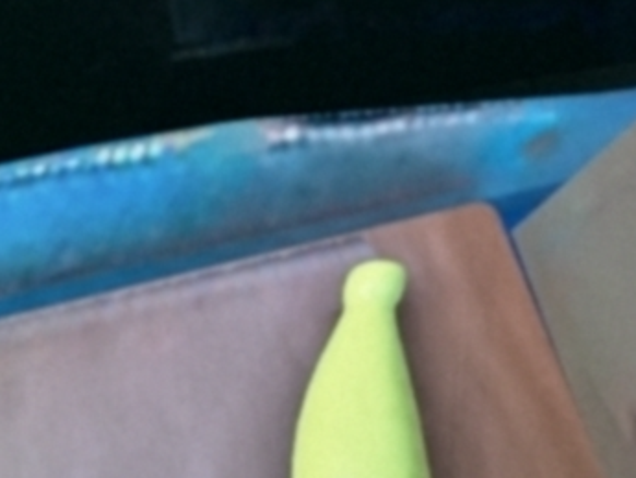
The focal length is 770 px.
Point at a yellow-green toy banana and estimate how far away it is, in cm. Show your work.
Location: (367, 432)
Edge pixels: (295, 443), (420, 427)
Size in the image = sqrt((420 - 295)**2 + (443 - 427)**2) = 126 px
Actual size ~ 2.9 cm
Depth = focal length * actual size / size in the image = 770 * 2.9 / 126 = 17.7 cm
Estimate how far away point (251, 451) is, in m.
0.197
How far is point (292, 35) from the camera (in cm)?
29.9
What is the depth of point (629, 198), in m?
0.180
